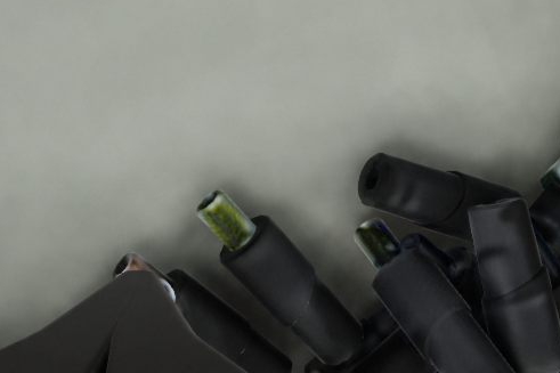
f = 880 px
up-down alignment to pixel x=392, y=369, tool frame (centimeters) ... down: 8.0
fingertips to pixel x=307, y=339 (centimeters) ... 12.9
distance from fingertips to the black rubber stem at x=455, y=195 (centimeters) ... 13.7
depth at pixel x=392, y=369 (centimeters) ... 23.0
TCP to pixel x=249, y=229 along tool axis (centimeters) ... 10.4
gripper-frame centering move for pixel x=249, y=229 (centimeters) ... right: 2.1 / down: 4.4
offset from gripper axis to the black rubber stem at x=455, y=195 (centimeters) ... right: 7.5 / down: 3.6
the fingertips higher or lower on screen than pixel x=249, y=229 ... lower
